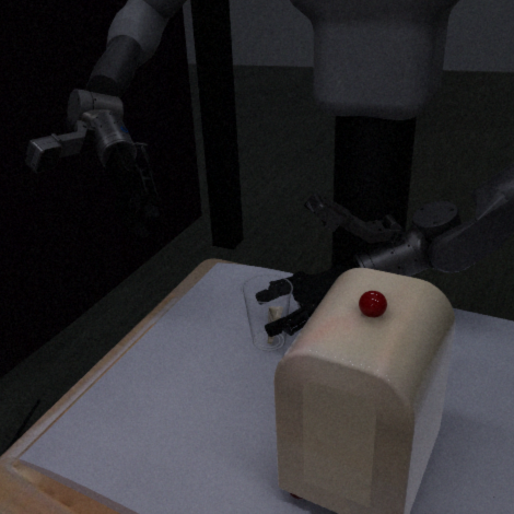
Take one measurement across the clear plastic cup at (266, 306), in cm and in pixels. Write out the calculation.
Real size ≈ 10.9 cm
Opposite edges: (266, 274), (266, 351)
Size in pixels = 351 - 274 = 77 px
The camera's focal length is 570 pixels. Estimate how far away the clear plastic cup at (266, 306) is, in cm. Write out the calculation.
Distance = focal length · real size / size in pixels = 570 · 10.9 / 77 = 80.7 cm
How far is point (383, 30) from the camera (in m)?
0.810
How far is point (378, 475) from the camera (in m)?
0.504
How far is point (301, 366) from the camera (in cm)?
49.3
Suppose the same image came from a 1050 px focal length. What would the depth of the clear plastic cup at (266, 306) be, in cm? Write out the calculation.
Distance = focal length · real size / size in pixels = 1050 · 10.9 / 77 = 148.6 cm
